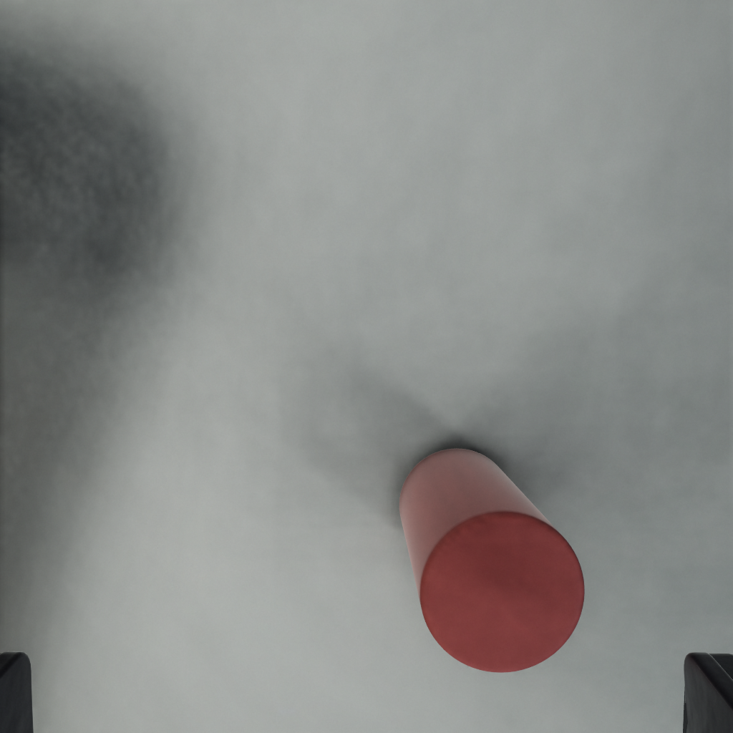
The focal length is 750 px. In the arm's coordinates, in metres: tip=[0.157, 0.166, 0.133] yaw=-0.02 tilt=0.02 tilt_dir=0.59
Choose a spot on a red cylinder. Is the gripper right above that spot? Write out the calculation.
Red cylinder: pixel (464, 574)
Spot straight below the gripper: (353, 525)
Offset right in the picture: about 0.020 m
Offset up in the picture: about 0.009 m (measured parallel to the ground, though from here the point appears below the landing spot)
Picture right, in the arm's axes = (cos(yaw), sin(yaw)) = (cos(-0.02), sin(-0.02)) = (1.000, -0.020)
Picture up, in the arm's axes = (-sin(yaw), cos(yaw)) = (0.020, 1.000)
Move = offset right * picture right + offset up * picture up = 0.020 * (1.000, -0.020) + 0.009 * (0.020, 1.000) = (0.020, 0.009) m
Goal = tip + move = (0.157, 0.166) + (0.020, 0.009) = (0.177, 0.175) m
Length of the move = sqrt(0.020^2 + 0.009^2) = 0.022 m
Lined up (within 0.02 m)? 0.022 >= 0.02, so no
